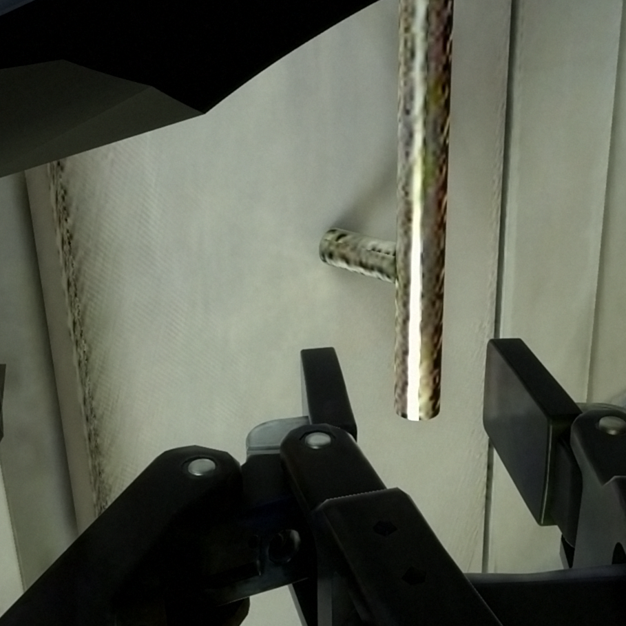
distance from camera to the point at (400, 408):
201 mm
the point at (363, 504) camera distance:
101 mm
3D dist the point at (363, 504) to the point at (253, 267):
104 mm
more remote of the point at (560, 549) and the point at (364, 56):
the point at (364, 56)
sensor-to-point at (343, 392) distance:
147 mm
the point at (253, 267) z distance from camera:
196 mm
direct distance the point at (400, 408)–the point at (364, 56):
91 mm
est. distance the point at (343, 392) to the point at (545, 463):
37 mm
